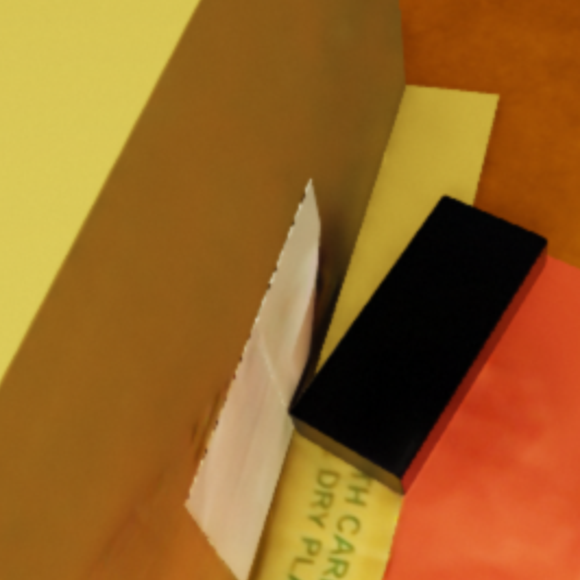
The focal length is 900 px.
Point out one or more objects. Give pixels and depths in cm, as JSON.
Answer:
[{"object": "cardboard box", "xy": [79, 232], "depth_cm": 44.6}, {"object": "black rectangular block", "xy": [437, 345], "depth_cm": 88.5}]

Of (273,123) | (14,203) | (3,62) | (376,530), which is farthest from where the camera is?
(376,530)

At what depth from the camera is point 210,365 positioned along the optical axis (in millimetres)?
654

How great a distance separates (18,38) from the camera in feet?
1.74

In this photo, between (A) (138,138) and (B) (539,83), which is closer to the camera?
(A) (138,138)

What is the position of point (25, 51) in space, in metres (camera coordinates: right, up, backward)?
(-0.152, 0.138, -0.523)

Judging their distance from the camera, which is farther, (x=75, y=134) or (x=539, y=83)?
(x=539, y=83)

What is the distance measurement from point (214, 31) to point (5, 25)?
0.12 metres

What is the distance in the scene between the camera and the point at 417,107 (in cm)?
112.5

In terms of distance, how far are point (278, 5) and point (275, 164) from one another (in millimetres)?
125

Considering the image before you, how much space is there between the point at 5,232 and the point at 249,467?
0.40m

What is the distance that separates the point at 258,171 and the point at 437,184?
1.434 feet

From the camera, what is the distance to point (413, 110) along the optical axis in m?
1.12

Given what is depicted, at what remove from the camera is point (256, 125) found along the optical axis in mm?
648

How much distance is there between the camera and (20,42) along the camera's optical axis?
1.732 ft

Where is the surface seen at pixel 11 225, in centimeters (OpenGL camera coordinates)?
(-13.7, 3.2, -45.4)

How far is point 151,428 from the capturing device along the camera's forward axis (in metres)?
0.57

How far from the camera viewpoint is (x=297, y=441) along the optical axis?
3.032ft
